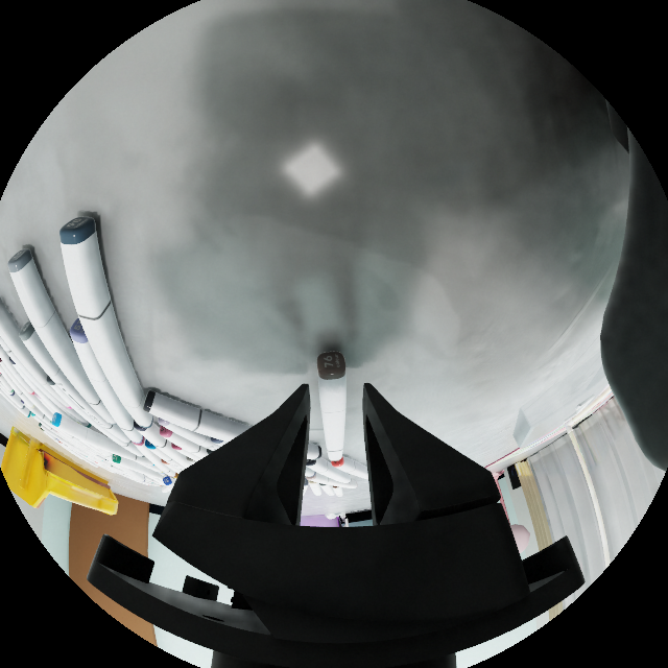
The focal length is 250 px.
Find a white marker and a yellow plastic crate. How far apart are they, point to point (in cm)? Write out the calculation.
White marker: at (335, 381), depth ≈ 11.1 cm
Yellow plastic crate: at (112, 502), depth ≈ 48.3 cm
Offset in the image plane ≈ 99.5 cm
Depth offset = 48.3 - 11.1 = 37.2 cm
Straight-line distance = √(offset in the image plane² + depth offset²) = √(99.5² + 37.2²) = 106.2 cm
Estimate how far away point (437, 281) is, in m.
0.09
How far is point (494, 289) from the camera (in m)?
0.10
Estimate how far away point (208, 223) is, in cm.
6.6
